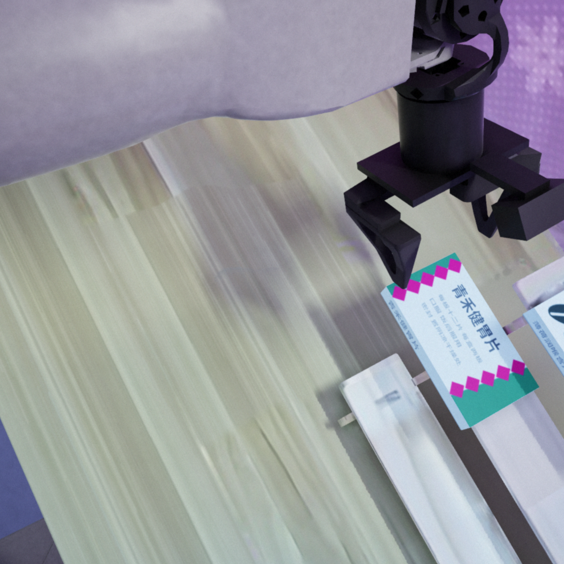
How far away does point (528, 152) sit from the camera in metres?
0.486

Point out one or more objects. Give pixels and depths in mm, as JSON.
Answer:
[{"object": "wooden tiered shelf", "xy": [423, 458], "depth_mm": 605}]

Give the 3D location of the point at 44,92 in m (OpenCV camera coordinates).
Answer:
(-0.096, -0.077, 0.270)

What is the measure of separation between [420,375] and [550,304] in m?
0.135

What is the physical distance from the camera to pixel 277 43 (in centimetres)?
31.9

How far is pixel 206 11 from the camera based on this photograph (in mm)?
297

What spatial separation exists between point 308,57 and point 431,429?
0.398m

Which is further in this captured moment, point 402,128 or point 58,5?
point 402,128

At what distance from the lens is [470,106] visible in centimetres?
42.8

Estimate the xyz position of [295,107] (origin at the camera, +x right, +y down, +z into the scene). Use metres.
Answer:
(0.007, -0.090, 0.343)

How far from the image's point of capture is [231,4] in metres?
0.301

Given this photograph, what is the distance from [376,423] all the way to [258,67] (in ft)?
1.263

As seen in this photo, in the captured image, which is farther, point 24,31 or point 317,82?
point 317,82

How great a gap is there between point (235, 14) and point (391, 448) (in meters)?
0.424

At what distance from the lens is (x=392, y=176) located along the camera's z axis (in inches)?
18.34

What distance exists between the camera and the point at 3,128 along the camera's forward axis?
269mm

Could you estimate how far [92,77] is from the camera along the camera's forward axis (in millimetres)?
277

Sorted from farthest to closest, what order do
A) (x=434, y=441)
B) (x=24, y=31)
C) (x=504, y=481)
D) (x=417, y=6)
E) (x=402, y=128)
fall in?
1. (x=434, y=441)
2. (x=504, y=481)
3. (x=402, y=128)
4. (x=417, y=6)
5. (x=24, y=31)
